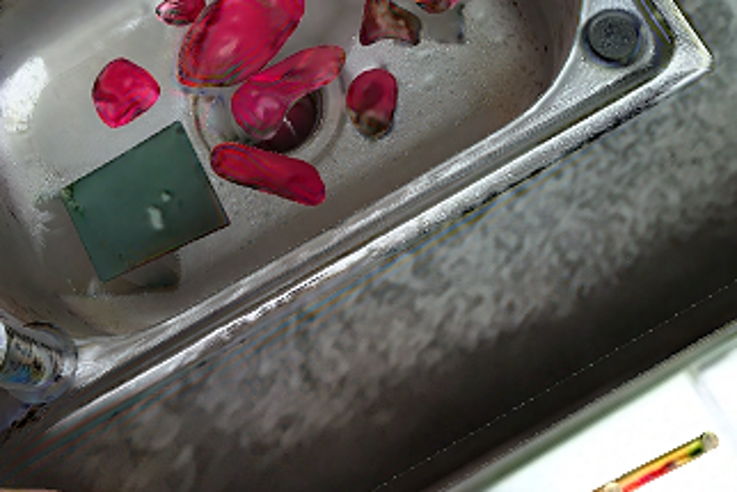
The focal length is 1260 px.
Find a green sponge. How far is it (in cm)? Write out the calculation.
Pixel: (147, 207)
Endpoints: (78, 235), (205, 171)
Size in the image = sqrt((205 - 78)^2 + (235 - 171)^2) = 142 px
True size ≈ 10.1 cm
Depth = focal length * true size / size in the image = 1260 * 10.1 / 142 = 89.6 cm
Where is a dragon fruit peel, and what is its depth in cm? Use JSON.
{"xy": [184, 3], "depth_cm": 94.8}
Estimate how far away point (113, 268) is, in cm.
89.3
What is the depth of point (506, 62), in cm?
91.0
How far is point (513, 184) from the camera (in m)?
0.725
